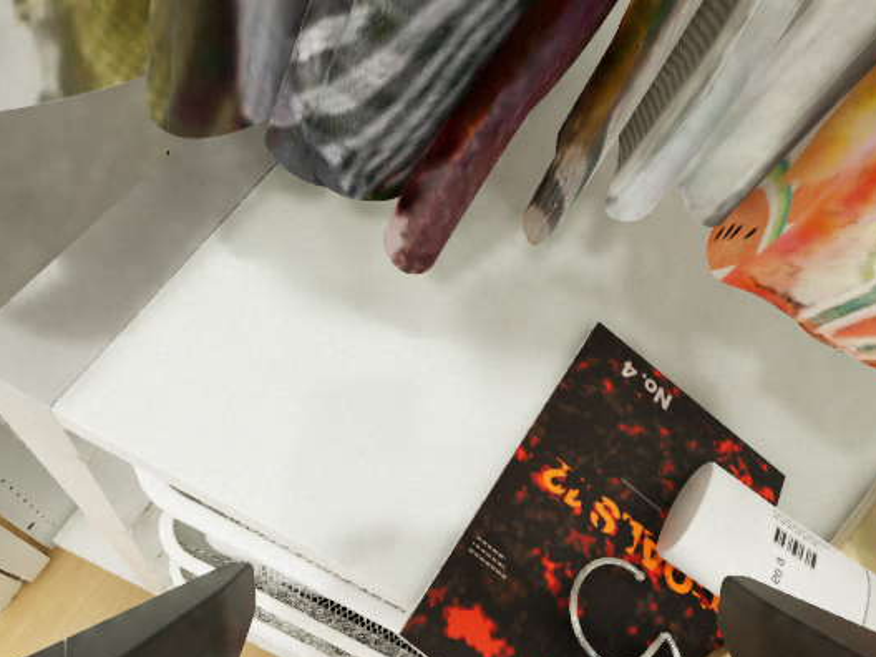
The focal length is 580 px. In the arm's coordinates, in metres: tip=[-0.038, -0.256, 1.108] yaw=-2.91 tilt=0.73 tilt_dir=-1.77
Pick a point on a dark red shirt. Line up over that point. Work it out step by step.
Dark red shirt: pixel (554, 29)
Going straight down, the gripper lands at: (234, 650)
Offset right in the image ~ -0.002 m
Offset up in the image ~ 0.107 m
Image right, in the arm's axes = (cos(yaw), sin(yaw)) = (cos(-2.91), sin(-2.91)) = (-0.973, -0.230)
Image up, in the arm's axes = (-sin(yaw), cos(yaw)) = (0.230, -0.973)
Move = offset right * image right + offset up * image up = -0.002 * (-0.973, -0.230) + 0.107 * (0.230, -0.973) = (0.027, -0.104) m
New position = tip + move = (-0.038, -0.256) + (0.027, -0.104) = (-0.011, -0.360) m
Distance to move = sqrt(0.027**2 + (-0.104)**2) = 0.107 m
Lined up already (within 0.02 m)? 0.107 >= 0.02, so no
